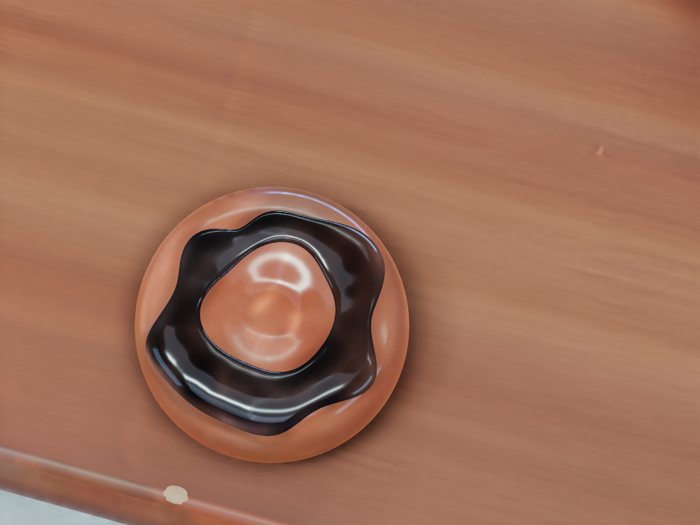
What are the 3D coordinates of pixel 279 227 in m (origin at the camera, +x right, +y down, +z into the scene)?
(-0.015, -0.008, 0.528)

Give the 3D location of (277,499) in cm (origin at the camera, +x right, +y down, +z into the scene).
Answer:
(-1.6, 5.3, 53.8)

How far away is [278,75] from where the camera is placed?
0.567 meters

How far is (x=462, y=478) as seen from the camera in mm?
540

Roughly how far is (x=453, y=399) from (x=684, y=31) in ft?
0.347

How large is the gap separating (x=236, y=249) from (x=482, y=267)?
0.062m

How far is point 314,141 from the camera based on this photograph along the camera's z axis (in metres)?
0.563

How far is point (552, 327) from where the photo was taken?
1.807 feet

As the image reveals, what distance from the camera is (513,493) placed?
539 millimetres

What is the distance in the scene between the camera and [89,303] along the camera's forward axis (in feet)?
1.804

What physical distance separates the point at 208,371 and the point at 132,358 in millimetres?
34

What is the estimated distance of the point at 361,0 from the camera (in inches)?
22.58

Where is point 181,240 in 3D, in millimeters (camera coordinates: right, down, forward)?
(-37, -5, 529)

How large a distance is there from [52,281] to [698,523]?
15.5cm

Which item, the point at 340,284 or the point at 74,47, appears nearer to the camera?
the point at 340,284

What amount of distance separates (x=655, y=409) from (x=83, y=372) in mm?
129

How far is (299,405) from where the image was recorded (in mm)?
517

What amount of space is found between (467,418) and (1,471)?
105mm

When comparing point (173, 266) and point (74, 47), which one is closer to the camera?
point (173, 266)

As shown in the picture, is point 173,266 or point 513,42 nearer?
point 173,266

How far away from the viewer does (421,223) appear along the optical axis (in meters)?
0.557
